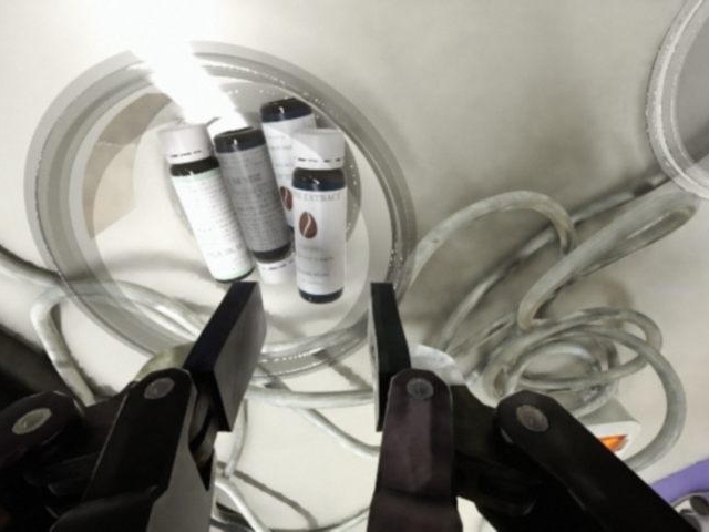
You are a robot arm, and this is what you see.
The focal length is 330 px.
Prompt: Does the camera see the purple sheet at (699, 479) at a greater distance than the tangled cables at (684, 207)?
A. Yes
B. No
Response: A

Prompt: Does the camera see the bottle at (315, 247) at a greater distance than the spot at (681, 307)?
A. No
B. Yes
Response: A

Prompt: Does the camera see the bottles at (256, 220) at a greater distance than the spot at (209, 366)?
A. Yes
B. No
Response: A

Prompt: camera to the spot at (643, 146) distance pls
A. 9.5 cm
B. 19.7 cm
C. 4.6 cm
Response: B

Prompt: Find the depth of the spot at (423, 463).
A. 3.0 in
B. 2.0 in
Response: B

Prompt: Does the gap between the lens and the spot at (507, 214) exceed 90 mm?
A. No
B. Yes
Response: B

